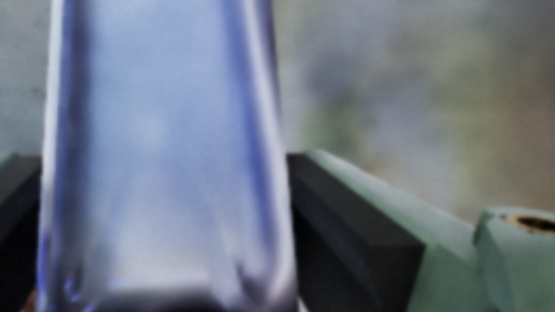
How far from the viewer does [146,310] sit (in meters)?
0.072

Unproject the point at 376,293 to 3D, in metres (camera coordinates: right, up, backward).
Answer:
(0.012, -0.019, -0.057)

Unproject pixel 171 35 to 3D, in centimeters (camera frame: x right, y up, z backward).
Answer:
(-2.9, 2.9, -10.2)

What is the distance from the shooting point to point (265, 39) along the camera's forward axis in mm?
99

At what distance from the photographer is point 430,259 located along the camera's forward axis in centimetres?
5.6

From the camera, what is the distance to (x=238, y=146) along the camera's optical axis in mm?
94

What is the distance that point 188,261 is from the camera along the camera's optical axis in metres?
0.079

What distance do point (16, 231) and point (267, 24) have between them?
72 millimetres

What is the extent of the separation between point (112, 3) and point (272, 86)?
0.048 meters

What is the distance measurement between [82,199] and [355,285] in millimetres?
57

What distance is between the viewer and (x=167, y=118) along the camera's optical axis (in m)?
0.092

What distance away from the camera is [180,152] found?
0.294 feet

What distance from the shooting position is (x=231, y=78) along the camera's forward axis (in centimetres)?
10.1

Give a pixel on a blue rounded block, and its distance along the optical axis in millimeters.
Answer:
[152, 157], 87 millimeters
